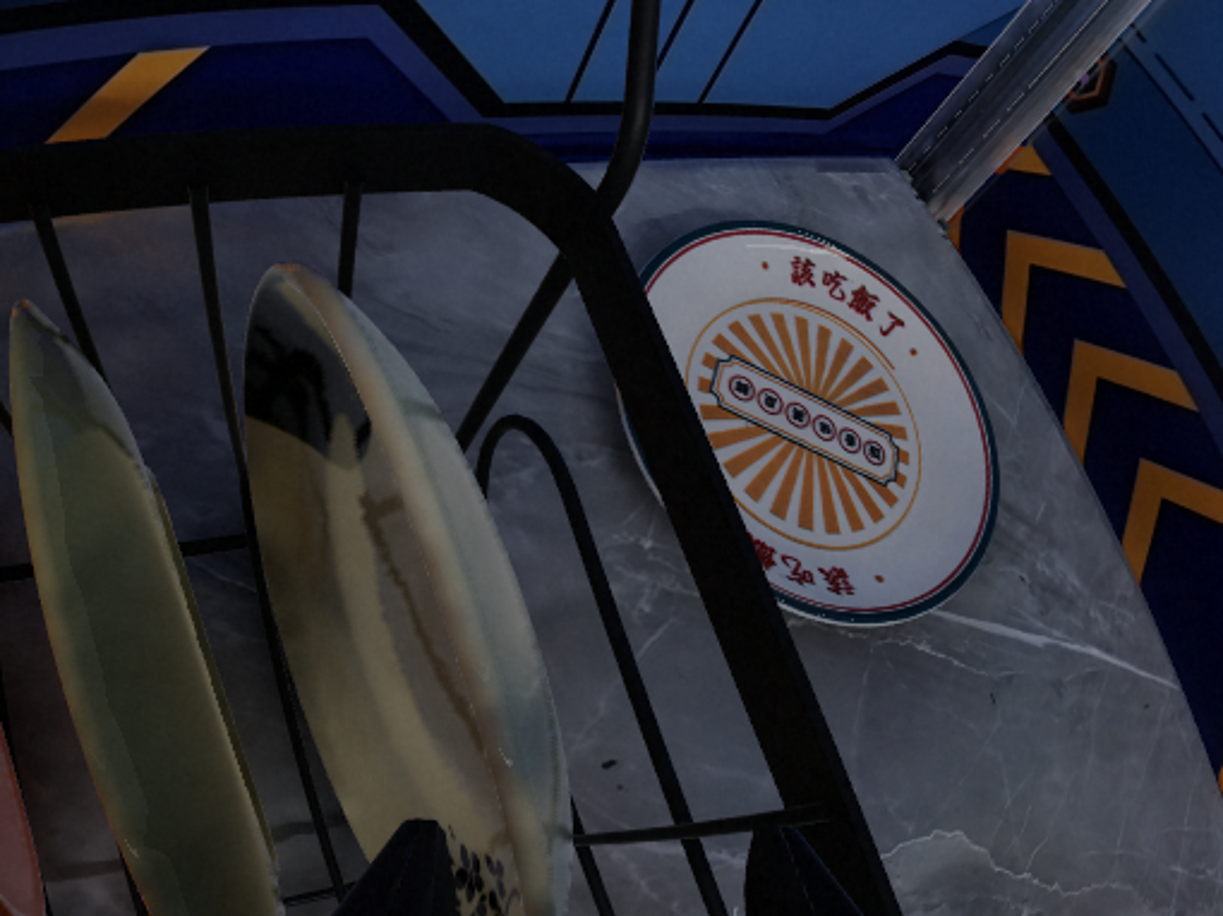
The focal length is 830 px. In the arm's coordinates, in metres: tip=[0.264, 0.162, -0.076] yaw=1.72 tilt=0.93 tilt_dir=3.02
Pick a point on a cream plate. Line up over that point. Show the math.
Cream plate: pixel (406, 715)
Spot straight below the gripper: (566, 865)
Gap right in the picture ≈ -0.015 m
Gap up in the picture ≈ 0.030 m
Picture right, in the arm's axes = (cos(yaw), sin(yaw)) = (cos(1.72), sin(1.72)) = (-0.149, 0.989)
Picture up, in the arm's axes = (-sin(yaw), cos(yaw)) = (-0.989, -0.149)
Move = gap right · picture right + gap up · picture up = -0.015 · (-0.149, 0.989) + 0.030 · (-0.989, -0.149) = (-0.027, -0.019) m
New position = tip + move = (0.264, 0.162) + (-0.027, -0.019) = (0.237, 0.143) m
Distance to move = √((-0.027)² + (-0.019)²) = 0.033 m
Lined up already (within 0.02 m)? 0.033 ≥ 0.02, so no
